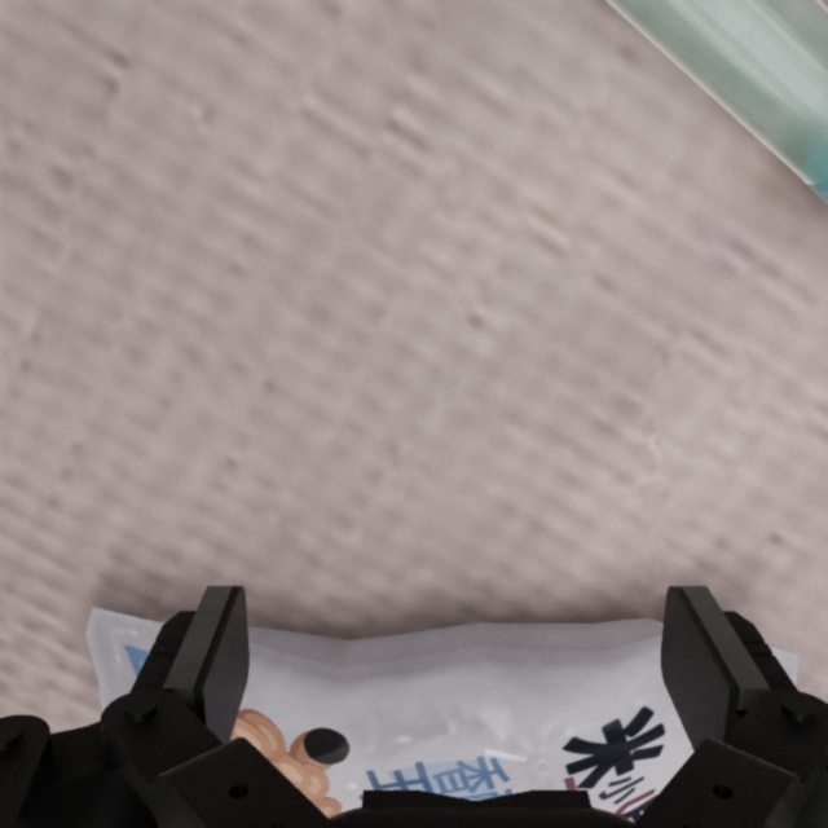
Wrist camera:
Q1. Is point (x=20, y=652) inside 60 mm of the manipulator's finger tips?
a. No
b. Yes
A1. a

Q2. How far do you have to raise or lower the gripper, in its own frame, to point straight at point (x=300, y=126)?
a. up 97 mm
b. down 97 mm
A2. a

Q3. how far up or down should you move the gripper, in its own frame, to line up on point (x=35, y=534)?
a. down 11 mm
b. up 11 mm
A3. a

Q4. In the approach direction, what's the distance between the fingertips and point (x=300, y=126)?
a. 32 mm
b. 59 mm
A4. b

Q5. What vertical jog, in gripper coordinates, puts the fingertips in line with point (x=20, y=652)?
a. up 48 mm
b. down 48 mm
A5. b

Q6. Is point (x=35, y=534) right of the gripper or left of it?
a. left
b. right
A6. a

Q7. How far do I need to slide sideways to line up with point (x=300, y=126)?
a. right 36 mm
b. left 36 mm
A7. b

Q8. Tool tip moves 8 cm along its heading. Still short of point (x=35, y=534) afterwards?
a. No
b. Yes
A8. a

